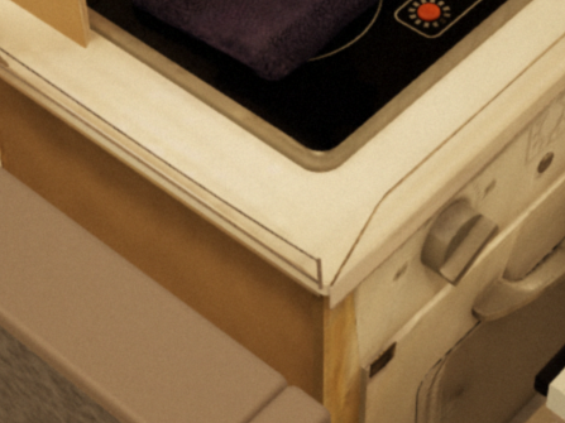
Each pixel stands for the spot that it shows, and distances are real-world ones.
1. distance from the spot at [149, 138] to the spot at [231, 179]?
Roughly 51 mm.
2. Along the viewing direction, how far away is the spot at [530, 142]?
Roughly 983 mm from the viewpoint.
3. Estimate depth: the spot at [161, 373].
Estimated at 567 mm.
